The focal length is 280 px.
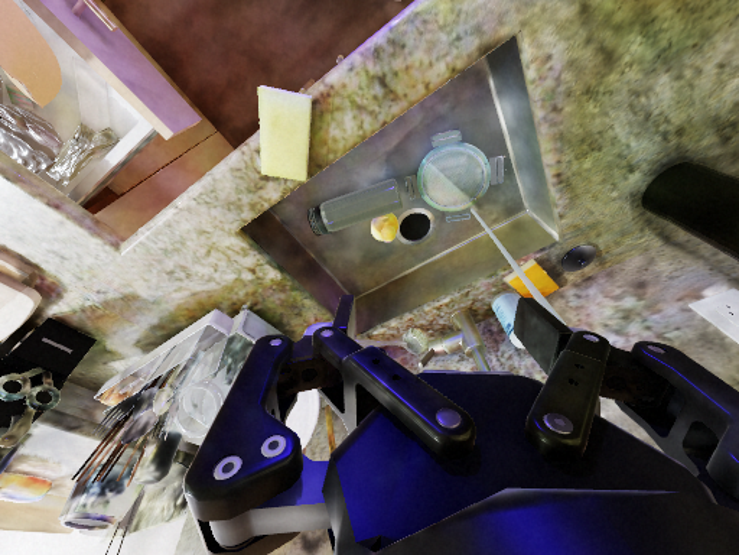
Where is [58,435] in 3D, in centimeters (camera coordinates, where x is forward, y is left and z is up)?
(70.5, 77.1, -39.2)

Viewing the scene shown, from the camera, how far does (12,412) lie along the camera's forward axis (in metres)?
0.517

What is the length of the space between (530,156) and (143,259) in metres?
0.759

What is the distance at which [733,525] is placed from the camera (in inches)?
1.24

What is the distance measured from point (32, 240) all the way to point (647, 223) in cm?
114.9

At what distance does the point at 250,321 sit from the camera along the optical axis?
0.592 metres

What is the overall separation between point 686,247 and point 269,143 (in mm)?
815

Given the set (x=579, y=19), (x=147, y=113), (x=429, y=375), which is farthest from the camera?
(x=147, y=113)

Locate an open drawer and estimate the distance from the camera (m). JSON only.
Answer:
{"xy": [133, 120], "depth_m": 0.505}

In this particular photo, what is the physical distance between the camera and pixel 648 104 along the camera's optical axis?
0.432 m

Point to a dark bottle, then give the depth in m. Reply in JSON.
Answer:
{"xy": [687, 204], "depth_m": 0.454}

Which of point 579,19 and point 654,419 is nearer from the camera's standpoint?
point 654,419

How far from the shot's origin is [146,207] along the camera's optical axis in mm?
647

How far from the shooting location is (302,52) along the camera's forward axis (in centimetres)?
102.7

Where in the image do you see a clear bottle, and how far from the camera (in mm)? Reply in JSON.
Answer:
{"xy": [383, 197], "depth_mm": 595}

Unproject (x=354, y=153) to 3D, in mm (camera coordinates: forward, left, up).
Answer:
(598, 32, 259)

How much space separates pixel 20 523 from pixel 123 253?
1.111 metres

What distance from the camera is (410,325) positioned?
0.712 metres

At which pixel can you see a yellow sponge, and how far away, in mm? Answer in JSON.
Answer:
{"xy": [292, 139], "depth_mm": 409}

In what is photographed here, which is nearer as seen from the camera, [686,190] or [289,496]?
[289,496]

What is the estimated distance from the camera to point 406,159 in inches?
24.15
